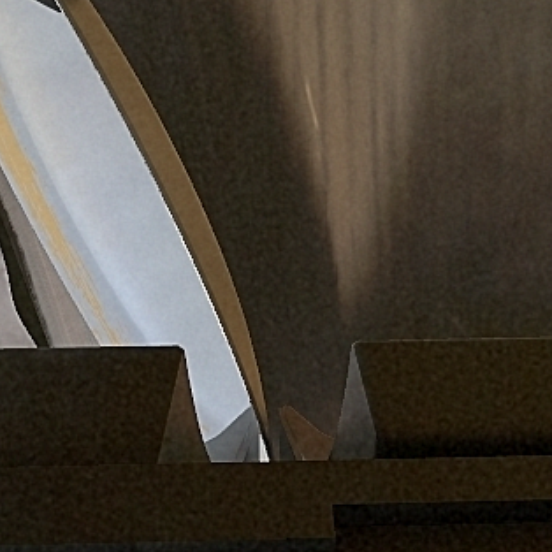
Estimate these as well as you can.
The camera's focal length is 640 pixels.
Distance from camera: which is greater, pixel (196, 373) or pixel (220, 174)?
It's pixel (196, 373).
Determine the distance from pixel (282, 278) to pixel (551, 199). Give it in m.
Straight line: 0.085 m.
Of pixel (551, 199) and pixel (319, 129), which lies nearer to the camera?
Pixel (551, 199) is in front.
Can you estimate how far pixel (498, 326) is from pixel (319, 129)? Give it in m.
That's roughly 0.047 m.
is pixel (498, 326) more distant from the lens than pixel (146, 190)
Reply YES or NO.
NO
